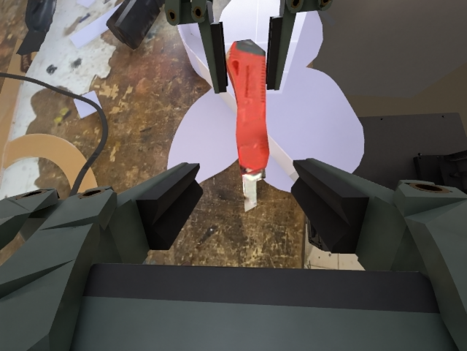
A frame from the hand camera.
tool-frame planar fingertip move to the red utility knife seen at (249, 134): 0.3 centimeters right and 2.3 centimeters up
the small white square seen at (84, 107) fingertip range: 43.4 centimeters
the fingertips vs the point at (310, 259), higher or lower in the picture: higher
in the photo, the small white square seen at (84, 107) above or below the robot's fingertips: above
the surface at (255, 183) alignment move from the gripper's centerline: 0.9 centimeters right and 2.0 centimeters down
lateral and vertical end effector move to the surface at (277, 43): 2.4 centimeters right and 9.4 centimeters up
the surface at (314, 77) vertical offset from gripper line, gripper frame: 11.9 centimeters up
